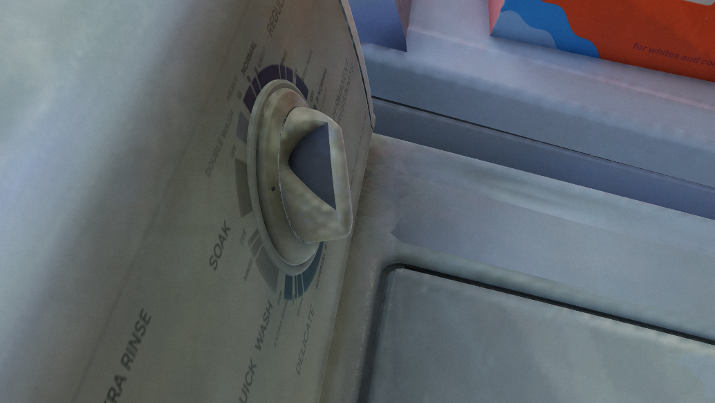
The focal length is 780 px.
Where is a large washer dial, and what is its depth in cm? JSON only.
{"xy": [300, 167], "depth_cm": 29.0}
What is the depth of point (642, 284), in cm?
42.8
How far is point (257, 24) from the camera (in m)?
0.294
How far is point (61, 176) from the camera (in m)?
0.193
